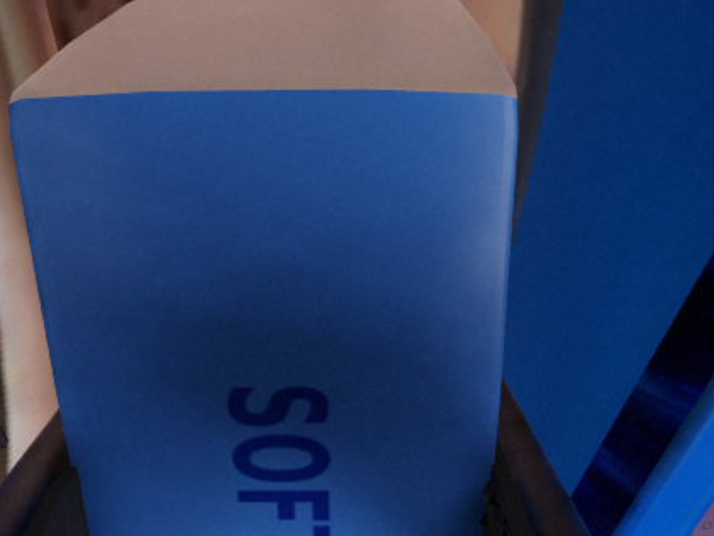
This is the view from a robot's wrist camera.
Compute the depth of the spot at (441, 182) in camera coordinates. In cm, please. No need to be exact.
9cm
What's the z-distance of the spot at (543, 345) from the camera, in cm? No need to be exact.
41cm
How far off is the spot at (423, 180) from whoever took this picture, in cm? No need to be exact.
9cm
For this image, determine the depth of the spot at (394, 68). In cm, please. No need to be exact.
9cm
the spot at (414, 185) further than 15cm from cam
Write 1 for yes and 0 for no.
0
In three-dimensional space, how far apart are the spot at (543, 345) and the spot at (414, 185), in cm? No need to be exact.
34cm
